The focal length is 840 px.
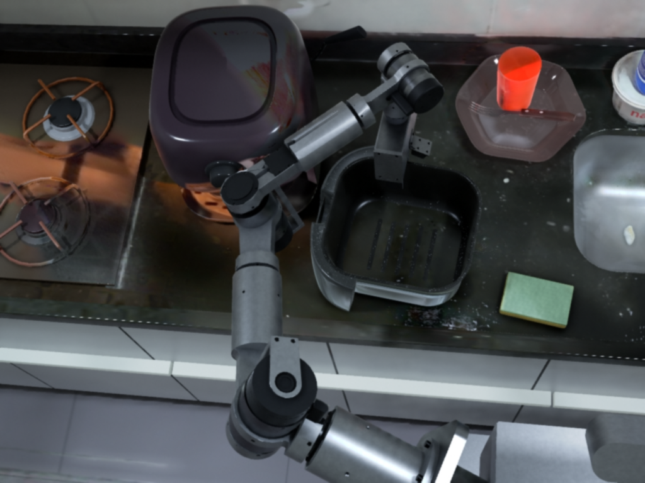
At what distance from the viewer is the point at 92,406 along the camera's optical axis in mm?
2260

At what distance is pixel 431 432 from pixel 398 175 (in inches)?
17.38

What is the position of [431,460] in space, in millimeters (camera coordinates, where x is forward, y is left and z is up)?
(934, -122, -244)

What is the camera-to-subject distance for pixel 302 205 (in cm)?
149.1

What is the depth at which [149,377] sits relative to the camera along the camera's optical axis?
1.926 metres

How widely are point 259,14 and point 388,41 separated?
314 mm

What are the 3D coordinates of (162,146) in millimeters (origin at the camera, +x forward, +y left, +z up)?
(1307, 250, 148)

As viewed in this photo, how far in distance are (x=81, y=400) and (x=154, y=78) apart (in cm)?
122.5

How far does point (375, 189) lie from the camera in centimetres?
150.9

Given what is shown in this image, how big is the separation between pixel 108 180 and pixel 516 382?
2.851ft

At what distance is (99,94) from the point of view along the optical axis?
1650 mm

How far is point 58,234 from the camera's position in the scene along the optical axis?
1.532 m

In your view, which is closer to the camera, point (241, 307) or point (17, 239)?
point (241, 307)

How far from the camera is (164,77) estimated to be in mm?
1327

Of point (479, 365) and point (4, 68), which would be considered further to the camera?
point (4, 68)

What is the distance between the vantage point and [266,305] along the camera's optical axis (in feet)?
3.531

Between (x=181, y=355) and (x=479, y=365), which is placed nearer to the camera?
(x=479, y=365)
